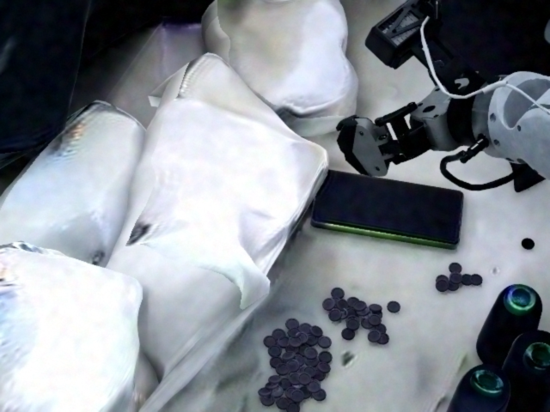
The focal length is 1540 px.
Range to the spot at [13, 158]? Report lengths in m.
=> I'd estimate 1.63 m.
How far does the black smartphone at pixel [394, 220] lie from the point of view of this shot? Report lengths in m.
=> 1.72 m.
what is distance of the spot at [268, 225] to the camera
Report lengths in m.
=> The spot at [268, 225] sits about 1.63 m away.
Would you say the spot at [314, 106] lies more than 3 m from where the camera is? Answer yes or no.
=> No
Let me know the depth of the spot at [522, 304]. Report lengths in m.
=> It's about 1.55 m away.
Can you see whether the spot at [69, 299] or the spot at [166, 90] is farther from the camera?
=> The spot at [166, 90] is further.
